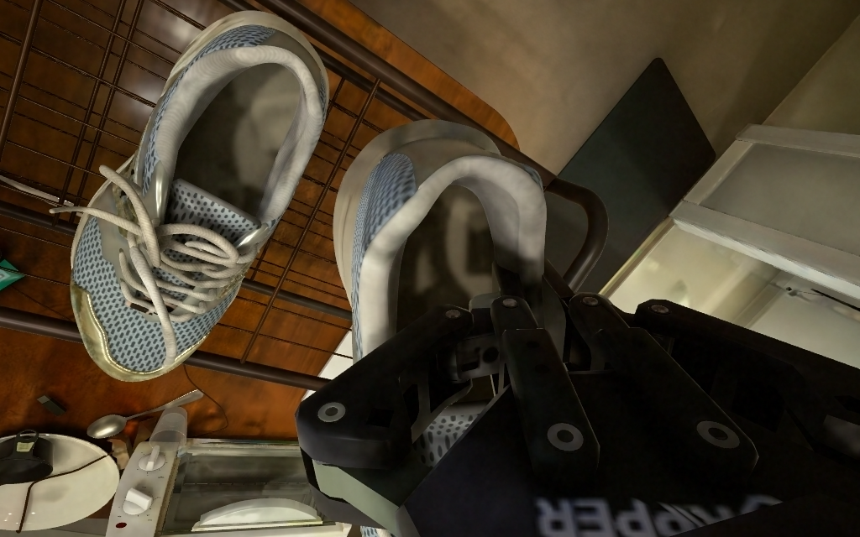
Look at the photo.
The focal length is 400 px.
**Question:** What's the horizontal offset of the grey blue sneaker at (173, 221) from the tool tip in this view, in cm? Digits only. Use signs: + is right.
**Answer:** -17.1

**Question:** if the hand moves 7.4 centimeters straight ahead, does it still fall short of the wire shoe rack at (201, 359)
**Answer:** yes

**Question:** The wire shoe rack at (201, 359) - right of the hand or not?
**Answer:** no

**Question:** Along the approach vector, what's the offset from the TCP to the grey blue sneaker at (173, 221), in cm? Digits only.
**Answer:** 4.4

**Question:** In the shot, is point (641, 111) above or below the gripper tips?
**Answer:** above

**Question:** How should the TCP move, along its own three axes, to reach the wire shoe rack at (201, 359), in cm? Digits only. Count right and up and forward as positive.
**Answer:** (-23.8, -13.5, 13.2)

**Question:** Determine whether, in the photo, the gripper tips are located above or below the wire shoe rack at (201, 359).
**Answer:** above

